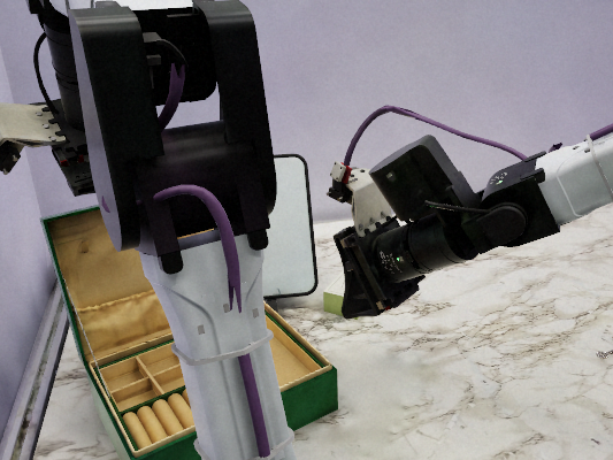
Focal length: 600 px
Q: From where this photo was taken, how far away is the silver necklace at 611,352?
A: 75.8 centimetres.
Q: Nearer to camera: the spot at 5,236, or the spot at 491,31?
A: The spot at 5,236.
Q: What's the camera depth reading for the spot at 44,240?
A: 104.7 centimetres.
